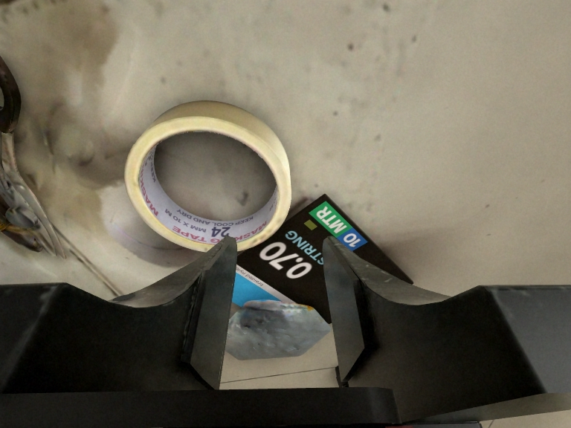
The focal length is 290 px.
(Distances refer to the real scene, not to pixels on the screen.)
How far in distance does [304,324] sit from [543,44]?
246mm

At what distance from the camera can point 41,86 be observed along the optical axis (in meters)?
0.149

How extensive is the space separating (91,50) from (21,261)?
18.5 centimetres

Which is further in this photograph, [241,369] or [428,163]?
[241,369]

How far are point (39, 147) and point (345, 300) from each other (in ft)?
0.629

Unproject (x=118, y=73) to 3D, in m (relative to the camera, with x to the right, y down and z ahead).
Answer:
(-0.084, -0.071, 0.146)

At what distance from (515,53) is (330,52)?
93mm

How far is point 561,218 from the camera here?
0.216 metres

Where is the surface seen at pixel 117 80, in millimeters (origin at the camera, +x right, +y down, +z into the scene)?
(-86, -68, 149)

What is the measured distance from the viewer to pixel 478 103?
6.33 inches

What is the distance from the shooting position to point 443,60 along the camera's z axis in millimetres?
147

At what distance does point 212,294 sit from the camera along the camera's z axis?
0.330ft

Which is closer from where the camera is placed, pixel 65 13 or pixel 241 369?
pixel 65 13

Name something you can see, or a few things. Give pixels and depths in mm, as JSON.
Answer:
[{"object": "cream masking tape roll", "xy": [185, 229], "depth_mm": 189}, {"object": "black scissors", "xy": [42, 229], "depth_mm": 203}]

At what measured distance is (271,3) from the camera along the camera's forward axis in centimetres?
13.0

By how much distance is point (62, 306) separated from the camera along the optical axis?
0.036 metres

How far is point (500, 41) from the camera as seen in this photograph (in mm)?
142

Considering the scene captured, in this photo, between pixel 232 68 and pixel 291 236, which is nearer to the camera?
pixel 232 68
